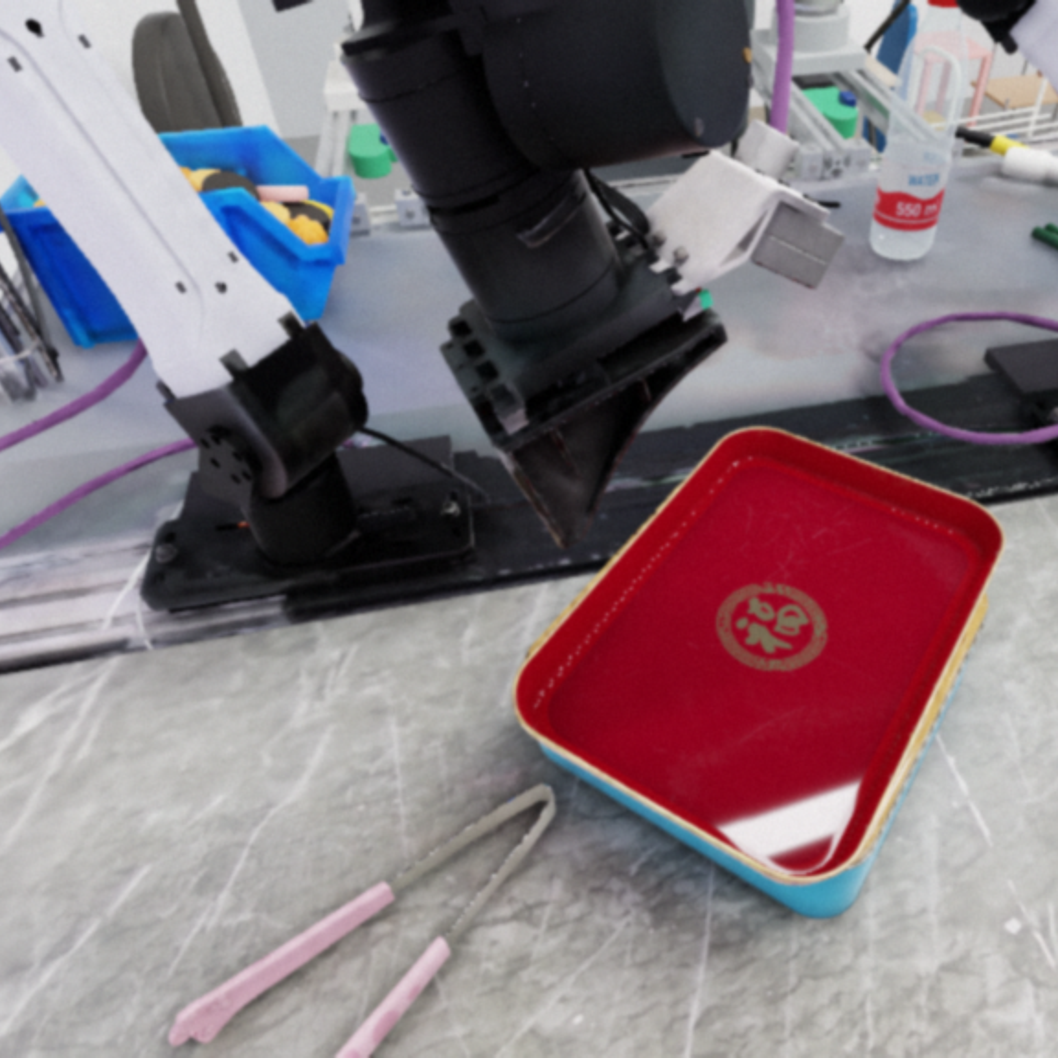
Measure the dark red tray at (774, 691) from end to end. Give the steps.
Real size ≈ 16.8 cm
Opposite edges: (613, 560), (925, 716)
Size in pixels = √((925 − 613)² + (716 − 560)²) = 349 px
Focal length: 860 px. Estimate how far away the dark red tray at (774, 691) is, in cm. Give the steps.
Depth = focal length × real size ÷ size in pixels = 860 × 16.8 ÷ 349 = 41.4 cm
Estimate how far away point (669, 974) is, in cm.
38.5
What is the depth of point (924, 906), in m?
0.403
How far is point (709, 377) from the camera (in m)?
0.692
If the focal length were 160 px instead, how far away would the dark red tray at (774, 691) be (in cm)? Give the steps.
Depth = focal length × real size ÷ size in pixels = 160 × 16.8 ÷ 349 = 7.7 cm
